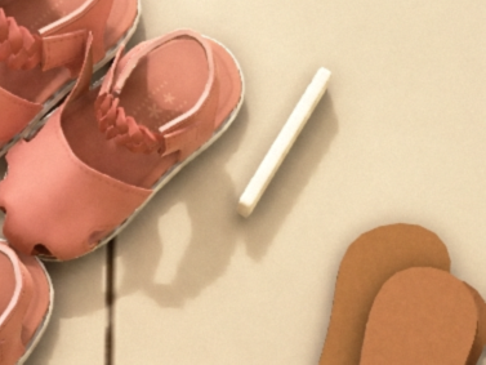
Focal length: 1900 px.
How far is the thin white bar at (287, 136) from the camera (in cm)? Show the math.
Actual size ≈ 8.5 cm
Endpoints: (240, 214), (328, 69)
Size in the image = sqrt((328 - 240)^2 + (214 - 69)^2) = 170 px
Depth = focal length * actual size / size in the image = 1900 * 8.5 / 170 = 95.0 cm
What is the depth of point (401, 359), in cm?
91.1
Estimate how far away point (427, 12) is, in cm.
99.0
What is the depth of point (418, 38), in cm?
98.5
